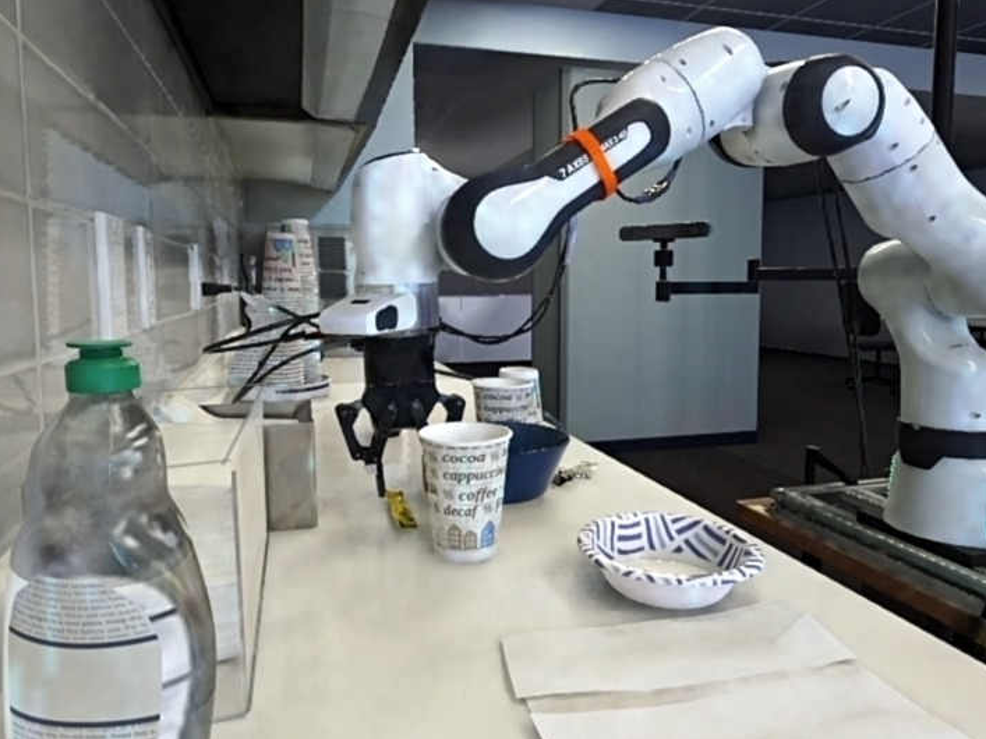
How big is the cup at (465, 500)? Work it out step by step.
Real span: about 13.4 cm
Opposite edges: (465, 422), (465, 561)
Apparent span = 561 - 422 = 139 px
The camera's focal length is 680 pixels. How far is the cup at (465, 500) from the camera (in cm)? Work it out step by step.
Distance from the camera = focal length * real span / apparent span = 680 * 13.4 / 139 = 65.6 cm
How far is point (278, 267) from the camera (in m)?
1.429
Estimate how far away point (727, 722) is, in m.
0.394
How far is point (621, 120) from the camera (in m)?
0.649
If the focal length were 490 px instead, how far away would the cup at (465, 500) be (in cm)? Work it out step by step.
Distance from the camera = focal length * real span / apparent span = 490 * 13.4 / 139 = 47.2 cm
